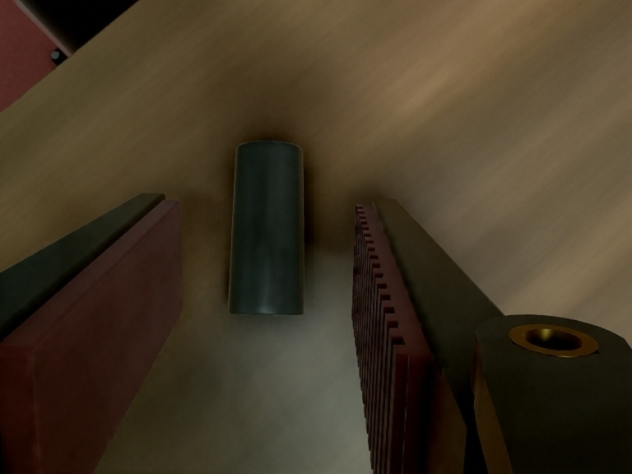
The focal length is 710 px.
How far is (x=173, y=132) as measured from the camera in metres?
0.171

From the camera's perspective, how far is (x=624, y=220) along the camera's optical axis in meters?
0.169

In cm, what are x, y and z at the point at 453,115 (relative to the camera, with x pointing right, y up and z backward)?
(3.3, 2.9, -17.2)

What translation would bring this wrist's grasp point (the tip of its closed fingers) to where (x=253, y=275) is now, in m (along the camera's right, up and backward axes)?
(-0.005, -0.004, -0.023)

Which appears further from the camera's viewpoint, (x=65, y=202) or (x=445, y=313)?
(x=65, y=202)

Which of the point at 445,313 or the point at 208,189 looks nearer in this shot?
the point at 445,313

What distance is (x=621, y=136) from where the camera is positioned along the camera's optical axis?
0.171 metres

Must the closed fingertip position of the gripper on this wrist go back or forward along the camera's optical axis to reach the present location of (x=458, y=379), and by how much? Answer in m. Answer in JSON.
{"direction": "back", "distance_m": 0.075}

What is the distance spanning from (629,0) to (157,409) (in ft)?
0.490

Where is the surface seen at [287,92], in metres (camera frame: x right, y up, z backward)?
(-0.007, 0.035, -0.172)

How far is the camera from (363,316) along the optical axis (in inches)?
4.01

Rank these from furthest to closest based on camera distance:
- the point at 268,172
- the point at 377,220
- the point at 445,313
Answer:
the point at 268,172 → the point at 377,220 → the point at 445,313

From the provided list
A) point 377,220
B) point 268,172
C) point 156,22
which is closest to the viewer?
point 377,220

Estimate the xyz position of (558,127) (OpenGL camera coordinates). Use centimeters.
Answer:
(5.8, 2.6, -17.1)

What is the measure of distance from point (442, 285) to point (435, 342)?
0.017 m

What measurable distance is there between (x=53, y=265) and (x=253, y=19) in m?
0.109

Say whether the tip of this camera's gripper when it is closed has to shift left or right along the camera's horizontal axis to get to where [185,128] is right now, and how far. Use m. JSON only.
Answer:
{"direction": "left", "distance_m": 0.022}

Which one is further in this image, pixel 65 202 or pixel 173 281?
pixel 65 202

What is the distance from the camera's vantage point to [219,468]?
16.3cm

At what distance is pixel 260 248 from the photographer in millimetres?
152

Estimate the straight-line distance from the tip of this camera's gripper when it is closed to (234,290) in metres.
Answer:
0.028

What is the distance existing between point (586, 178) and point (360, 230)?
0.267ft

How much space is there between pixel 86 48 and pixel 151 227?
8.6 centimetres

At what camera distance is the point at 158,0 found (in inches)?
6.87

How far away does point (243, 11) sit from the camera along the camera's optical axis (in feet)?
0.571

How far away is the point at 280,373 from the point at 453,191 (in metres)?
0.059

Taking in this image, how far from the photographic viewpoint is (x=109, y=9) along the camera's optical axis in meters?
0.576
